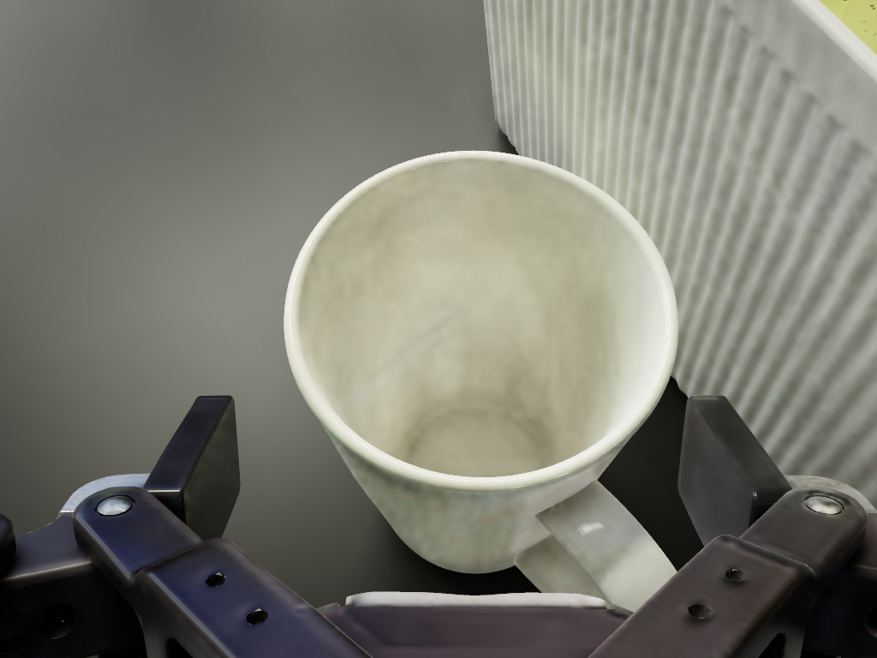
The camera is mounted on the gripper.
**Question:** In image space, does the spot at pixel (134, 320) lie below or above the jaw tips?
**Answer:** Above.

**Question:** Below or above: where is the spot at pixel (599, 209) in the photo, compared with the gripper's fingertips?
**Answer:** Above.

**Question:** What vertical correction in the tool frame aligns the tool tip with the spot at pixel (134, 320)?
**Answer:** Down 1.1 inches.

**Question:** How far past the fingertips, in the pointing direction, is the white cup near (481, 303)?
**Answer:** 2.7 inches.

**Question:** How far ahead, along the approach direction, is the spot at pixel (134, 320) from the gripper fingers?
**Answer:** 5.0 inches.

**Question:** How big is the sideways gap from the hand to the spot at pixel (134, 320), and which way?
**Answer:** Left 4.4 inches.

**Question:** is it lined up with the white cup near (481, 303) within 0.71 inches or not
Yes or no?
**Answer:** Yes.

